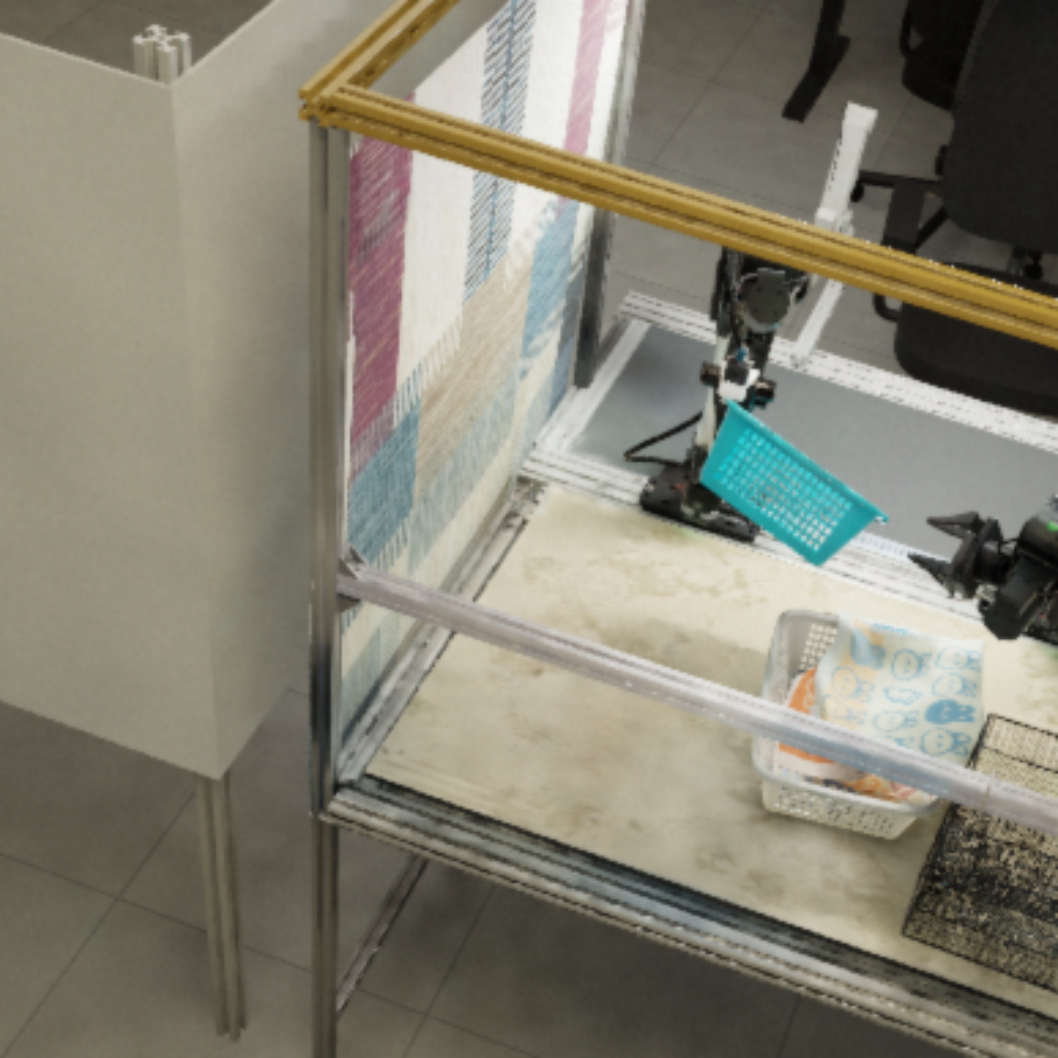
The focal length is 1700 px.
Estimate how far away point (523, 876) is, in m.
2.263
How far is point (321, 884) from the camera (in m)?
2.486
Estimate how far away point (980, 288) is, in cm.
149.1
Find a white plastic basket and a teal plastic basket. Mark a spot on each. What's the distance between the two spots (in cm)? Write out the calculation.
White plastic basket: pixel (903, 816), depth ≈ 228.7 cm
Teal plastic basket: pixel (728, 446), depth ≈ 216.8 cm
Gap across the image ≈ 53.2 cm
Depth gap = 228.7 − 216.8 = 11.9 cm
Straight-line distance = √(gap across the image² + depth gap²) = √(53.2² + 11.9²) = 54.5 cm
